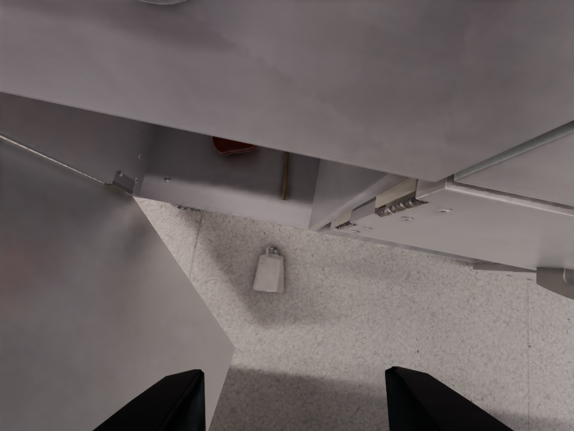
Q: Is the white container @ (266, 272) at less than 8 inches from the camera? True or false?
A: False.
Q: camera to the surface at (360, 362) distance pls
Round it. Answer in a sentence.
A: It's roughly 18 inches from the lens.
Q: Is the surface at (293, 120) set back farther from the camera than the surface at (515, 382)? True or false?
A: False.
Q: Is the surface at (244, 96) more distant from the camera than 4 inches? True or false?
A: False.
